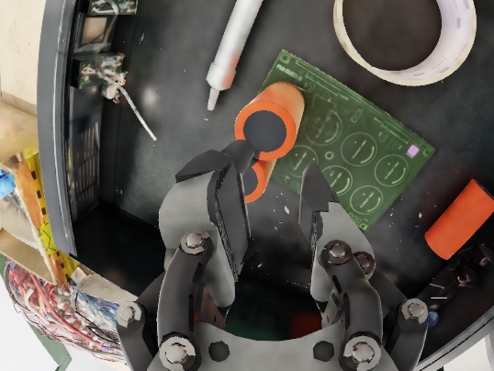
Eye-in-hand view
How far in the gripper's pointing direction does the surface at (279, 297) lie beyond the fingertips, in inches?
It's 1.1 in.
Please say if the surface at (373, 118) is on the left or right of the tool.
Easy: right.
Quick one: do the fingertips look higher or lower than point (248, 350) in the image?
In the image, the fingertips appear higher than point (248, 350).
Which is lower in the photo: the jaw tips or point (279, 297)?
In the photo, point (279, 297) appears lower than the jaw tips.
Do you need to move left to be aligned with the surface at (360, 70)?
No.
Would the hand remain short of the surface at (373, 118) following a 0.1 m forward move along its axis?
No.
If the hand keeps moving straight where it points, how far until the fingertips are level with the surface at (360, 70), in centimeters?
10.1 cm.
